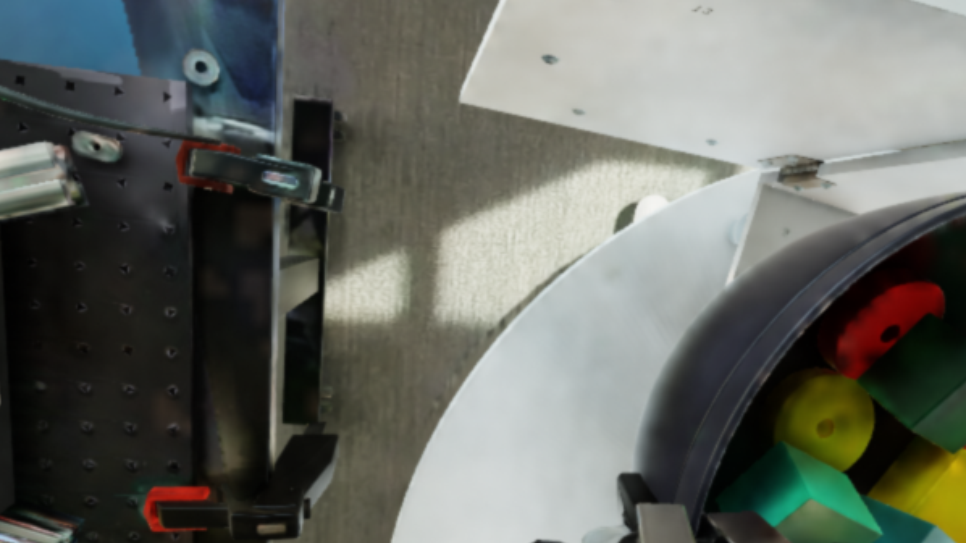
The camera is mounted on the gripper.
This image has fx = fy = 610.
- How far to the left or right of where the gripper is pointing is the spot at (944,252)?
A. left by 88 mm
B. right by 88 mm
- B
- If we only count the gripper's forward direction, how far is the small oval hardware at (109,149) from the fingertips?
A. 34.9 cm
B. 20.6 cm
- B
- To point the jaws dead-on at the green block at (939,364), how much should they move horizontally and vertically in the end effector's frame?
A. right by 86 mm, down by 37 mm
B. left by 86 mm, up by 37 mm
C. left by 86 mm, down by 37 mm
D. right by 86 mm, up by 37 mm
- D
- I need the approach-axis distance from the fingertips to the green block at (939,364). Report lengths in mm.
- 19 mm
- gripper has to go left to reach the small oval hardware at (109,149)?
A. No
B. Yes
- B
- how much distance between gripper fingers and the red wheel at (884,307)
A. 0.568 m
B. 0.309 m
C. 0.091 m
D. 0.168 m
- C
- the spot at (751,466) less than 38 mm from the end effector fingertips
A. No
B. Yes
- A
